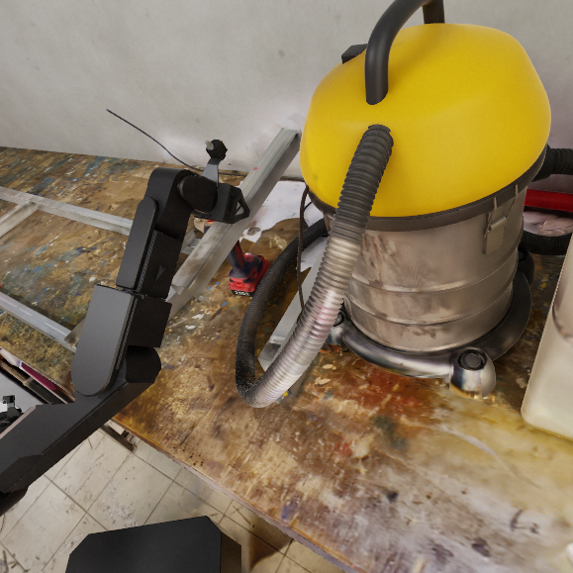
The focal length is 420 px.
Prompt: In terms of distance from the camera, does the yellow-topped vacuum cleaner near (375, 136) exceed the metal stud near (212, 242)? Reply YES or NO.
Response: NO

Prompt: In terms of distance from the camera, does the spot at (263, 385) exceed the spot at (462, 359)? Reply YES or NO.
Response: NO

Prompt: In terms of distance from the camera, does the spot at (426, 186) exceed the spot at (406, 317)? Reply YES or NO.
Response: NO

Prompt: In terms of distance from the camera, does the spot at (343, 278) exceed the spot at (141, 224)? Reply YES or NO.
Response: NO

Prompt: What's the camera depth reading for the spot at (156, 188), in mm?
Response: Approx. 675 mm

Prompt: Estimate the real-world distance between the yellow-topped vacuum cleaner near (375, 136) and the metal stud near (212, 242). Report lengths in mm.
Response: Approx. 418 mm

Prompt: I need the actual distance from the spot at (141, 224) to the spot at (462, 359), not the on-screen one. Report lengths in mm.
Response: Approx. 570 mm

